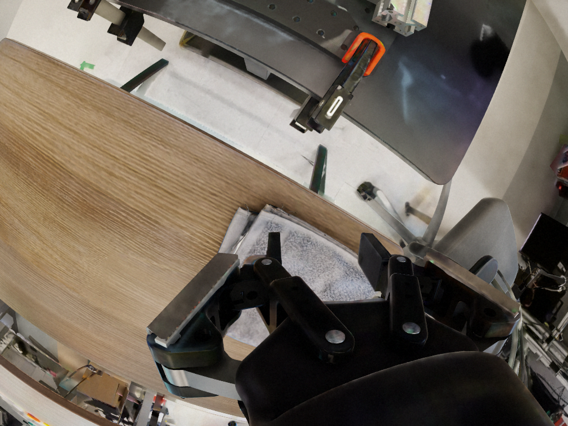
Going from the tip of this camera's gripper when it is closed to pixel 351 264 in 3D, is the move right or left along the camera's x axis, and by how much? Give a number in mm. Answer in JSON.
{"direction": "right", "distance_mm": 50}

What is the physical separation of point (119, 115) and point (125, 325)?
0.939 feet

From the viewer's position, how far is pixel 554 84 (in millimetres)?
915

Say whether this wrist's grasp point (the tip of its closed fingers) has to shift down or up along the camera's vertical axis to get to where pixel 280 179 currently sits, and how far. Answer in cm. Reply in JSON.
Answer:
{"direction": "up", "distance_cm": 5.4}

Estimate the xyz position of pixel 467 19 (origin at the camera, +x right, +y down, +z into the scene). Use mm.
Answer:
(223, -235, 212)

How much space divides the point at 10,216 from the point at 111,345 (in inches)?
10.04

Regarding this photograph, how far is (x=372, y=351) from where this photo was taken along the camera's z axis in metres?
0.073

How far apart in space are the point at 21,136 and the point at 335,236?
16.27 inches

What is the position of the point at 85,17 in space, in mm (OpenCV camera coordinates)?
(-191, -188, 160)

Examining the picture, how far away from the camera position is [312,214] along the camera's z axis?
28.5cm

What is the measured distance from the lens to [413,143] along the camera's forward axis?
0.855 feet

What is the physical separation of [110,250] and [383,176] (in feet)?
3.229

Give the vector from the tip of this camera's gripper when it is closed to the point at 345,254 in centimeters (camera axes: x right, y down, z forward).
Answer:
(4.3, 2.3, 10.5)

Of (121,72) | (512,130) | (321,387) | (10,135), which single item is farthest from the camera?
(512,130)

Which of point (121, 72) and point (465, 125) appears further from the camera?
point (121, 72)

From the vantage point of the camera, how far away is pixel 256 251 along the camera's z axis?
271 millimetres

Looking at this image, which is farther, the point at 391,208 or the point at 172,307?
the point at 391,208

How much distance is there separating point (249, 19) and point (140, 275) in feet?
1.008

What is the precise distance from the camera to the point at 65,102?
211mm

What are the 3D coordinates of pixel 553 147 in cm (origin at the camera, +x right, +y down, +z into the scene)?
(171.5, -41.8, 106.0)

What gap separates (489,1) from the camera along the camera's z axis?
0.202 metres

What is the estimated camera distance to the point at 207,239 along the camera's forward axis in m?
0.284

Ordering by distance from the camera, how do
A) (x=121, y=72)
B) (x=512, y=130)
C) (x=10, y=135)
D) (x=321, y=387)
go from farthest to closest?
(x=512, y=130) > (x=121, y=72) > (x=10, y=135) > (x=321, y=387)

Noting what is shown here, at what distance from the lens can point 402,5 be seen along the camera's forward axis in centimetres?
16.4

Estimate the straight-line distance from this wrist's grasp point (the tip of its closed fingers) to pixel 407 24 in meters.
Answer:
0.208

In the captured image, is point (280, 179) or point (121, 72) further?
point (121, 72)

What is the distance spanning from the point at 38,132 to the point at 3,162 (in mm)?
92
